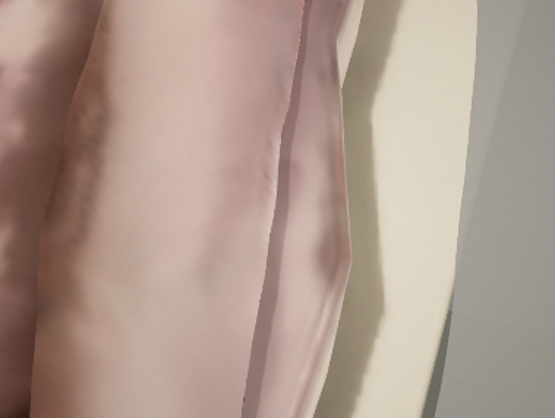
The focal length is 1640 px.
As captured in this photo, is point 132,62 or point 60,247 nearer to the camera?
point 60,247

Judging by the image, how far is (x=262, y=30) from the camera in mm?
333

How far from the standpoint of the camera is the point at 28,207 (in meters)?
0.308

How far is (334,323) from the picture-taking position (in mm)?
319

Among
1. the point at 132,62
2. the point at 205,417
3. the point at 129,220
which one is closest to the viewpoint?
the point at 205,417

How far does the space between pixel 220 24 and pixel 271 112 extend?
0.025m

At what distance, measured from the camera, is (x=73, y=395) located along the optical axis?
27.7 cm

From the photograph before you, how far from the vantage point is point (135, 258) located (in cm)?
29.6

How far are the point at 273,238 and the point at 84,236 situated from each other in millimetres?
38

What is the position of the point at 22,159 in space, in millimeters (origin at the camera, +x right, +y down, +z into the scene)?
(-48, -9, 313)

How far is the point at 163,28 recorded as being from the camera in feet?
1.087

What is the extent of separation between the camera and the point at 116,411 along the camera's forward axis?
0.276 metres

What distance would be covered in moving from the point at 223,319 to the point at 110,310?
2.0cm

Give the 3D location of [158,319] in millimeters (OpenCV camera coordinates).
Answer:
(-21, 19, 288)

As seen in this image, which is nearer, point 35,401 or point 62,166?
point 35,401

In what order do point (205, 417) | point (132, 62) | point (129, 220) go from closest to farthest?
point (205, 417) → point (129, 220) → point (132, 62)

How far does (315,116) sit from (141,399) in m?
0.080

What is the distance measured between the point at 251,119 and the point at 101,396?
68 mm

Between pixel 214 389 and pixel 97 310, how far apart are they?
0.085ft

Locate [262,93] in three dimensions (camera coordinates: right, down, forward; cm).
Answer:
(-0.3, -2.3, 32.3)

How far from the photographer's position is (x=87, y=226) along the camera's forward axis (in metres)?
0.299

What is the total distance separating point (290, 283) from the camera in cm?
31.0

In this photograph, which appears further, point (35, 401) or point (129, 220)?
point (129, 220)
